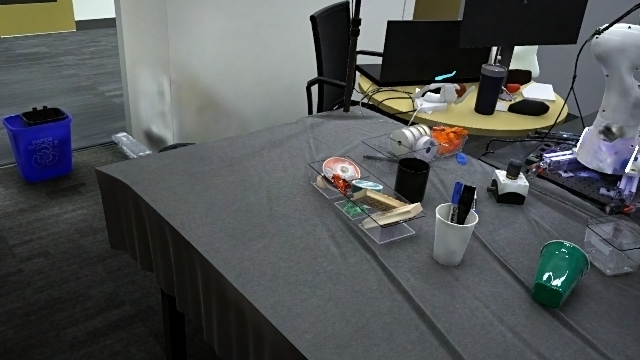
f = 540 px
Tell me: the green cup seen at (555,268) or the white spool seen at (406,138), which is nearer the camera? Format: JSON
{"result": "green cup"}
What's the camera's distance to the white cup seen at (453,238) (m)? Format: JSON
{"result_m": 1.12}
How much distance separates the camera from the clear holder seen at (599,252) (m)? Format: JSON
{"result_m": 1.18}
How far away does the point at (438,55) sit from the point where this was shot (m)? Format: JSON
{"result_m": 2.28}
